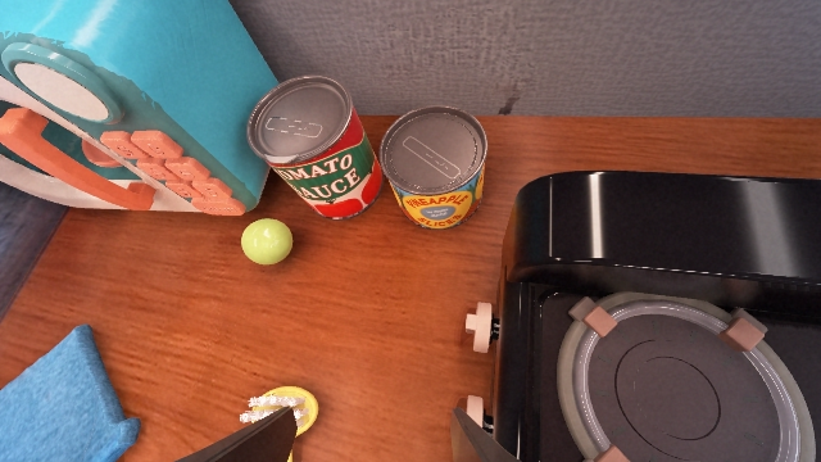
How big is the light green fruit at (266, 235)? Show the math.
Real size ~ 3.3 cm
Edge pixels: (266, 218), (266, 264)
Size in the image = 264 - 218 = 46 px
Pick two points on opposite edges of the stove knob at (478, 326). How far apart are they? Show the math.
Real size ~ 2.5 cm
Edge pixels: (478, 302), (478, 351)
Size in the image = 351 - 302 = 49 px
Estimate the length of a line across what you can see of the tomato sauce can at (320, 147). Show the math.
Real size ~ 6.3 cm
Edge pixels: (286, 182), (356, 112)
Size in the image = sqrt((356 - 286)**2 + (182 - 112)**2) = 99 px
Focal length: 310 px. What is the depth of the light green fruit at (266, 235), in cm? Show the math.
Depth = focal length * real size / size in the image = 310 * 3.3 / 46 = 22.2 cm
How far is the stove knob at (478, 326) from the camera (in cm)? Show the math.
Depth = focal length * real size / size in the image = 310 * 2.5 / 49 = 15.8 cm
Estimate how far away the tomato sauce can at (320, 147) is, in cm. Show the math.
Depth = focal length * real size / size in the image = 310 * 6.3 / 99 = 19.7 cm
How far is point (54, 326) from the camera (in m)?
0.258
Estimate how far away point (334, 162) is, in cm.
19.1
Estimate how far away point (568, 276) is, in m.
0.137
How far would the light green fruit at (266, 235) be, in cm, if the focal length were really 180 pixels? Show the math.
Depth = focal length * real size / size in the image = 180 * 3.3 / 46 = 12.9 cm
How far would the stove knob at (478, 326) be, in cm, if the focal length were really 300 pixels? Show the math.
Depth = focal length * real size / size in the image = 300 * 2.5 / 49 = 15.3 cm
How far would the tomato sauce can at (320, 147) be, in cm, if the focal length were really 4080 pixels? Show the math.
Depth = focal length * real size / size in the image = 4080 * 6.3 / 99 = 259.6 cm
